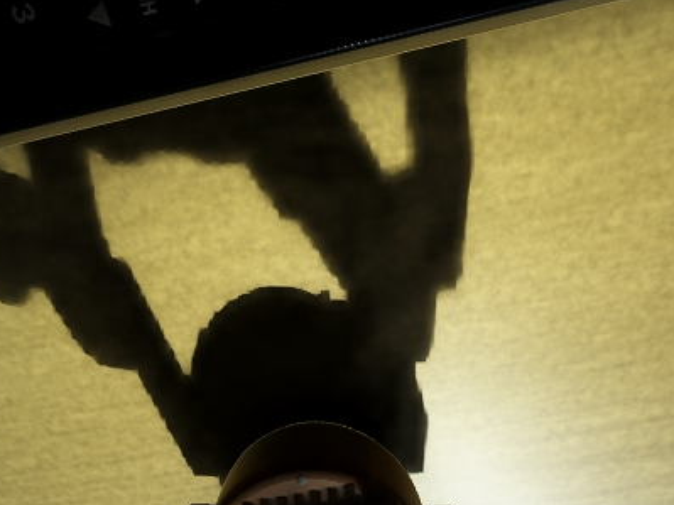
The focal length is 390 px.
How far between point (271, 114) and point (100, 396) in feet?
0.288

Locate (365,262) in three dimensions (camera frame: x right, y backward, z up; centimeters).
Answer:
(0.7, -9.2, -0.3)

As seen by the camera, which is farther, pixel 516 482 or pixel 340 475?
pixel 516 482

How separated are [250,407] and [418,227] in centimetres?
6.7

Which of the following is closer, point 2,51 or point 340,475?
point 2,51

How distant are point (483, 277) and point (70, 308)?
0.337 feet

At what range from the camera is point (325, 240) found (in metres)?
0.091

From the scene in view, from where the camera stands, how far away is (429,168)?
3.36 inches

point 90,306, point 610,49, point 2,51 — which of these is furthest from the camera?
point 90,306

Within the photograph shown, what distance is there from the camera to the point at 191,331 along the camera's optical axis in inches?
3.93

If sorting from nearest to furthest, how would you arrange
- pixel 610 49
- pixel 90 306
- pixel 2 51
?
pixel 2 51 → pixel 610 49 → pixel 90 306

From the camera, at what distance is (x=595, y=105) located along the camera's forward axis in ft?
0.263

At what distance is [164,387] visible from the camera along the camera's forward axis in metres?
0.105

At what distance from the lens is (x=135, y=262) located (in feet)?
0.311

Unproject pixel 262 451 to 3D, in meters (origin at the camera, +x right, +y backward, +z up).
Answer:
(-0.017, -0.088, -0.046)

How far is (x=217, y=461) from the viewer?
11.2 cm

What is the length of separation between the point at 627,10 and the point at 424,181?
5.0 cm

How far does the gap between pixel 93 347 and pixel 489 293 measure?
0.334 feet

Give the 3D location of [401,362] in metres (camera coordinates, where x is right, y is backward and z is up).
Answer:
(0.017, -0.100, -0.029)

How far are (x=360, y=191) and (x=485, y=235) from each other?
3.1cm

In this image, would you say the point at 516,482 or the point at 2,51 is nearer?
the point at 2,51

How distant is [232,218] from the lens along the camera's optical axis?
9.1 cm

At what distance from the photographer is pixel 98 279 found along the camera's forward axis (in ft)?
0.316
